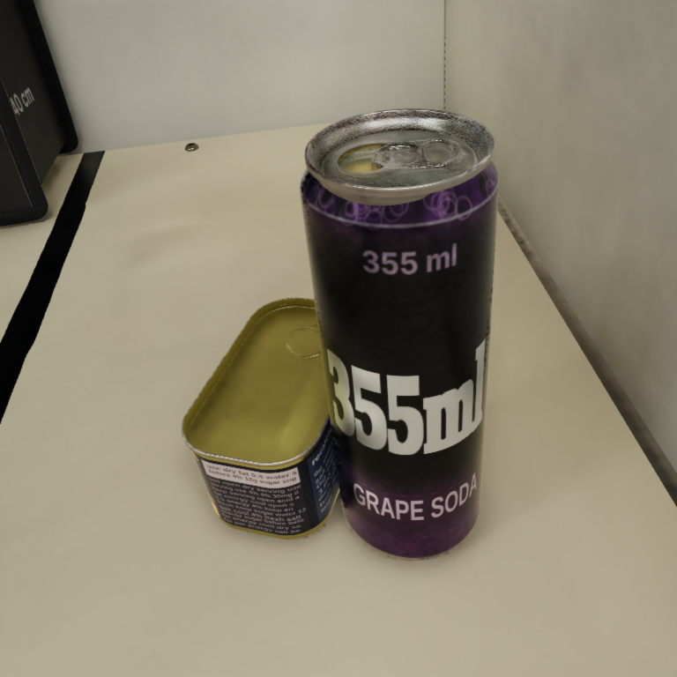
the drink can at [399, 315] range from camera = 19.5cm
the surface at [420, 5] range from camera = 58.4cm
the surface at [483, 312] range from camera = 20.9cm
